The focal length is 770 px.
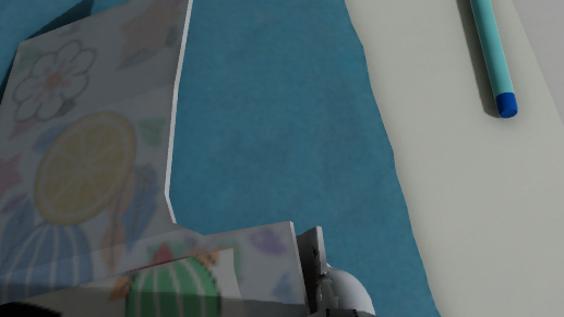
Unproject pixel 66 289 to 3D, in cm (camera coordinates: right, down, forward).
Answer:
(-7.8, 4.7, 27.8)

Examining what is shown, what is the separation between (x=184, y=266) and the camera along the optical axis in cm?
25.9

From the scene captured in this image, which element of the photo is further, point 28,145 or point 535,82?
point 535,82

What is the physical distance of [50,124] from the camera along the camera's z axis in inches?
12.76

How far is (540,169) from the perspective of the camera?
0.387 meters

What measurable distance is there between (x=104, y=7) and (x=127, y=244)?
16.3 centimetres

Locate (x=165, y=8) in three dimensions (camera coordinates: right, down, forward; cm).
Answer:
(-5.0, -6.5, 33.2)

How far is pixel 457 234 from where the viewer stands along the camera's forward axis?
0.363m

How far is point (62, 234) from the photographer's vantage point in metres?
0.291

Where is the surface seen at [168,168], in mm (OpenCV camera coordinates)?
(-42, 4, 282)

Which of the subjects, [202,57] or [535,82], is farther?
[535,82]

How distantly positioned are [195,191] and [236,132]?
37mm

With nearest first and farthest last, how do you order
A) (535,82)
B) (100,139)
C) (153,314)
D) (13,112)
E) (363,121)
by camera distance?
1. (153,314)
2. (100,139)
3. (13,112)
4. (363,121)
5. (535,82)

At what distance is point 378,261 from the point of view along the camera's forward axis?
34.2 cm

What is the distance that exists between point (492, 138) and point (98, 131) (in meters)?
0.200

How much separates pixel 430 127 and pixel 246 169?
101 millimetres

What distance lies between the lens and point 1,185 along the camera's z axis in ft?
1.054

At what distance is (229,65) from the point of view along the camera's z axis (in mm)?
384

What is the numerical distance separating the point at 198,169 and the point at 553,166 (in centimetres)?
18.0

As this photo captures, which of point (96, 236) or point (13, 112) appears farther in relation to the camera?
point (13, 112)

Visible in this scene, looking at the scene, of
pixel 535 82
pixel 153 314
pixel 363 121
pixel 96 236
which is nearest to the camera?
pixel 153 314

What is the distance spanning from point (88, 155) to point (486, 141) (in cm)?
20.0

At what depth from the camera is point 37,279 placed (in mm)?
286
